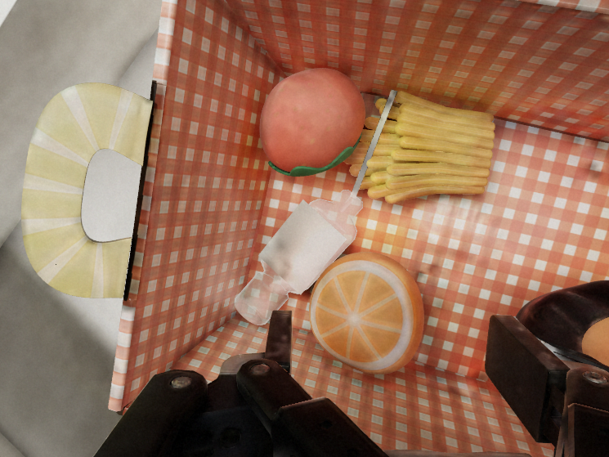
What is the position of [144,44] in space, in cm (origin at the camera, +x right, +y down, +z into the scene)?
(-9.2, -10.5, 26.4)

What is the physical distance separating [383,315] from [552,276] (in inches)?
3.66

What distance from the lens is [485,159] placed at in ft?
0.722

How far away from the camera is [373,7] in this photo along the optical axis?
164 mm

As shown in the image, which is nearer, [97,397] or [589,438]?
[589,438]

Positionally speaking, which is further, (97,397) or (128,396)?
(97,397)

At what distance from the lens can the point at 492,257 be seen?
0.793 feet

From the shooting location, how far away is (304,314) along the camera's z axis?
10.24 inches

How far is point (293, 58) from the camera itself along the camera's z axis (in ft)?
0.716

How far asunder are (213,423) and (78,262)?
0.316ft

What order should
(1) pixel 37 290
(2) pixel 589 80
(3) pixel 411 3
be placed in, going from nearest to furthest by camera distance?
(3) pixel 411 3, (2) pixel 589 80, (1) pixel 37 290

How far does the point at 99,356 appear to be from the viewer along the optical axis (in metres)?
0.294

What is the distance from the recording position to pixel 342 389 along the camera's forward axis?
220 mm

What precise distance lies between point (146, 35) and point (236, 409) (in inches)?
8.89

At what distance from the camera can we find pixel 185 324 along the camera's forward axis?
212 mm

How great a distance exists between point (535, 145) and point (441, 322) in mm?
99

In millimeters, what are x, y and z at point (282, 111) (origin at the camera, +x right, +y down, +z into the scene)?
(-10, -50, 201)
